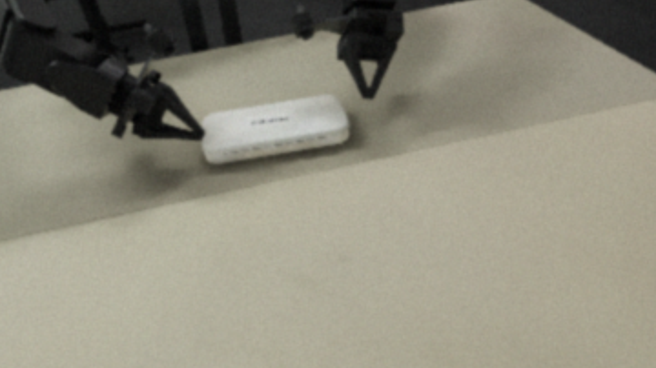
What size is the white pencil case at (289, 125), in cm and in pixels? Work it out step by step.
Physical size ≈ 20.1 cm
Edges: (202, 140), (347, 116)
Size in the image = √((347 − 202)² + (140 − 116)²) = 147 px
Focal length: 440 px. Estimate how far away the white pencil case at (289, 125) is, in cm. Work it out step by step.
Depth = focal length × physical size ÷ size in the image = 440 × 20.1 ÷ 147 = 60.2 cm
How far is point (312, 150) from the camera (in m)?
0.60
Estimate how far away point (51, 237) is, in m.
0.54
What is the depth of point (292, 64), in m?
0.79
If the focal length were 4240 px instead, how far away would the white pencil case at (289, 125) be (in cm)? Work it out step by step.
Depth = focal length × physical size ÷ size in the image = 4240 × 20.1 ÷ 147 = 579.8 cm
